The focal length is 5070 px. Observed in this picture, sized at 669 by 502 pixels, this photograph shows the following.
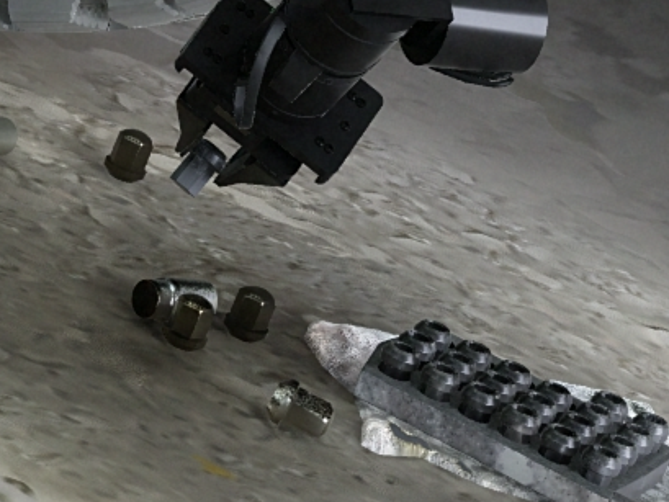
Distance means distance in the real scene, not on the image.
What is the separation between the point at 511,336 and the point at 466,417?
0.232 meters

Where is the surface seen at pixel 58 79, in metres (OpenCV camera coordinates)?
(-0.165, -0.102, 3.024)

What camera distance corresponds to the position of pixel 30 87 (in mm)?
2988

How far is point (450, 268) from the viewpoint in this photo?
117.18 inches

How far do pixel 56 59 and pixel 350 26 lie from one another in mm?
523

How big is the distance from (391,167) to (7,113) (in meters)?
0.298

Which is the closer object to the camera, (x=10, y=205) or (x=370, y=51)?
(x=370, y=51)

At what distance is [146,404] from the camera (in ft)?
8.443

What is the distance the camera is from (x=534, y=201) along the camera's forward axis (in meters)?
3.168

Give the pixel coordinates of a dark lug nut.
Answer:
[125,167]

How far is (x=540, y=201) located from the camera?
317.4 centimetres

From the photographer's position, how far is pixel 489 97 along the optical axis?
10.997 ft

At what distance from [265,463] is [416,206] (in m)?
0.526

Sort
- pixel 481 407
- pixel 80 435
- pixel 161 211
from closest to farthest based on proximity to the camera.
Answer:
pixel 80 435, pixel 481 407, pixel 161 211

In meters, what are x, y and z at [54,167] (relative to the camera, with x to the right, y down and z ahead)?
(-0.158, -0.047, 2.868)

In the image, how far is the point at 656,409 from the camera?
2882 mm

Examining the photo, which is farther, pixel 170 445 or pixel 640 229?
pixel 640 229

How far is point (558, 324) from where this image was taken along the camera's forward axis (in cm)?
295.8
